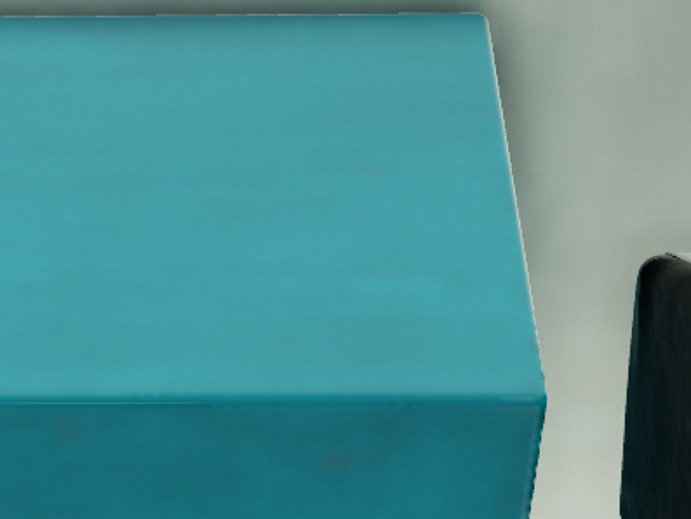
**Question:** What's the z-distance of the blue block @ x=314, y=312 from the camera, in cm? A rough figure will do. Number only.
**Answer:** 12

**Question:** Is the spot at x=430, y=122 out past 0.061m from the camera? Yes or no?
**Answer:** Yes

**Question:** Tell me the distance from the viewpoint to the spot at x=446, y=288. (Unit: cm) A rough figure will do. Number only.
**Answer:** 12

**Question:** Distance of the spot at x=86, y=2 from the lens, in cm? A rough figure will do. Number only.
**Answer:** 14

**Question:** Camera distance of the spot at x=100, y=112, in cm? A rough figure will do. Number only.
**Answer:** 13

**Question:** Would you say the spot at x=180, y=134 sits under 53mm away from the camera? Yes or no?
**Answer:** No

